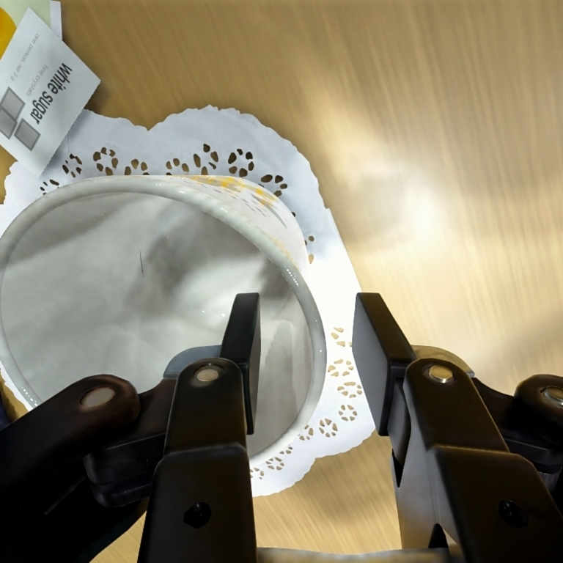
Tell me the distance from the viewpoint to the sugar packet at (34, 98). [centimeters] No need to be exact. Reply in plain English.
Estimated at 15 centimetres.
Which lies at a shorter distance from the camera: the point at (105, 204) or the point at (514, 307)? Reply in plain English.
The closer one is the point at (105, 204).
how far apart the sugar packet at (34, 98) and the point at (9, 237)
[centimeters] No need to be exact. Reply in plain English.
Somewhere around 10 centimetres.
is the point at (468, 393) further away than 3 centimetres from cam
yes
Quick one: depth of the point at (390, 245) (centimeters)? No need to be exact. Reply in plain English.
17 centimetres or so.
